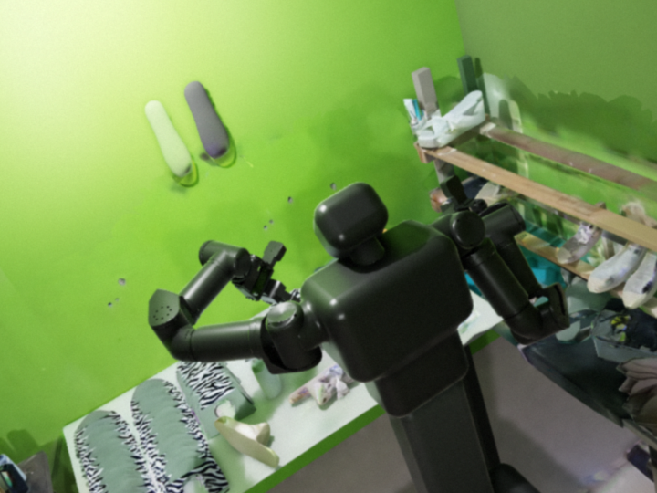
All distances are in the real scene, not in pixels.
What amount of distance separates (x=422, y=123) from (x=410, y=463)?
3.439ft

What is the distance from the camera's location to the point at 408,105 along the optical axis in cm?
219.6

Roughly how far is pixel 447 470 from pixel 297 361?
1.828 ft

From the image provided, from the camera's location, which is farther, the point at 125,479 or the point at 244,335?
the point at 125,479

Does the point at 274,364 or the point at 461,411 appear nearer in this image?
the point at 274,364

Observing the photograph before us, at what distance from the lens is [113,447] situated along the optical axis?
1.960 m

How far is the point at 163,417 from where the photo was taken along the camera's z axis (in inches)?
78.63

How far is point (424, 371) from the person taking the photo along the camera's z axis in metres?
1.573

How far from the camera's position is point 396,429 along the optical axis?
68.27 inches

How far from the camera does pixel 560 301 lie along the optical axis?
65.40 inches

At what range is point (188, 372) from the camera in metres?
2.135

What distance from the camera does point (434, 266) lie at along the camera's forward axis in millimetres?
1462

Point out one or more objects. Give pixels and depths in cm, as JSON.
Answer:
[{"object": "wooden shoe rack", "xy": [618, 233], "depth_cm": 157.3}, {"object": "beige shoe", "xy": [246, 442], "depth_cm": 176.3}]

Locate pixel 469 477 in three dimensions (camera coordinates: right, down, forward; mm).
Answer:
(366, 598, 1801)

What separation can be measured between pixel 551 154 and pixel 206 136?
958mm

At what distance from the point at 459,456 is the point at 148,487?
0.799 m

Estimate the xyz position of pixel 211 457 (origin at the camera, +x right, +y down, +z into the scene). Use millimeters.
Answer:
(-305, 550, 1816)
